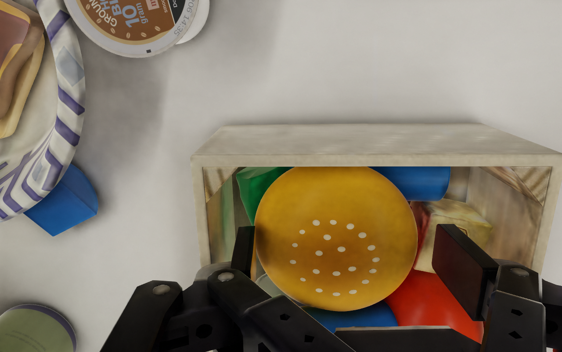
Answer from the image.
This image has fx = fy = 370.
What's the camera-distance offset of the spot at <94, 98> beyond the orange toy bun located at <319, 228>? Use a full sentence. The distance from the camera to the spot at <94, 98> exceeds that to the orange toy bun located at <319, 228> by 2 inches.
Let me know the depth of the spot at <250, 346>. Tell me briefly. The camera depth at the spot at <250, 346> is 4 inches.
What's the spatial distance between the spot at <523, 267> and the spot at <250, 346>? Use a full sentence. The distance from the spot at <523, 267> to the spot at <250, 346> is 4 inches.
